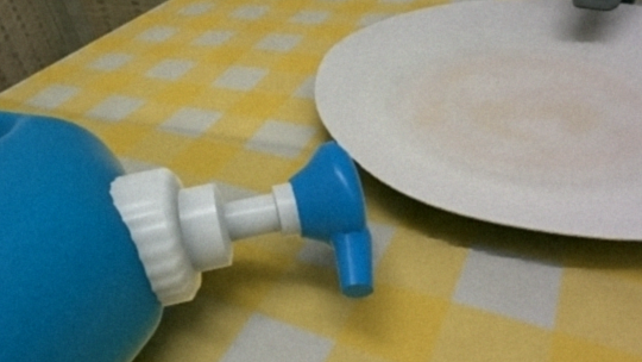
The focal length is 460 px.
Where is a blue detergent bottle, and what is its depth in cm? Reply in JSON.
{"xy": [318, 193], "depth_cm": 12.6}
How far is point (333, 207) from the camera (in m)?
0.12
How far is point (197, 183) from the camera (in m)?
0.21
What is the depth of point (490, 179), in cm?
17.9
